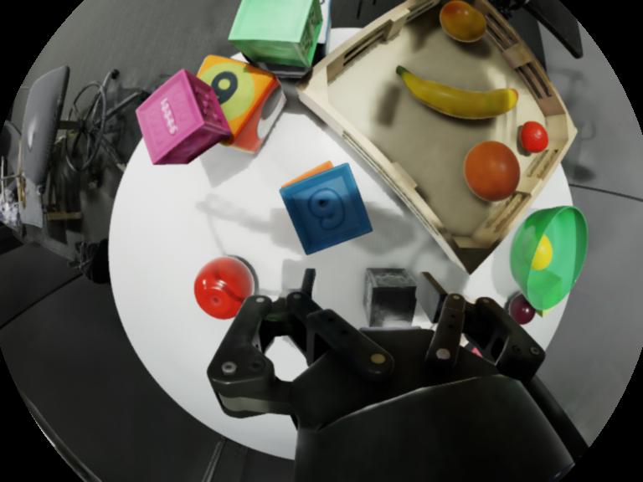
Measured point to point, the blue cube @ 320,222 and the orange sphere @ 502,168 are 0.194 metres apart.
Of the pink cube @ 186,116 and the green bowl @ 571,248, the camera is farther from the green bowl.
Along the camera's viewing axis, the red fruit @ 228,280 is 0.236 metres out.
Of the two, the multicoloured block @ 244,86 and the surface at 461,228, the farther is the surface at 461,228.
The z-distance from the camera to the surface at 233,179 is 0.268 metres.
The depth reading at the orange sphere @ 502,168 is 0.179 metres.
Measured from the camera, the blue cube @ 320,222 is 0.172 metres away.
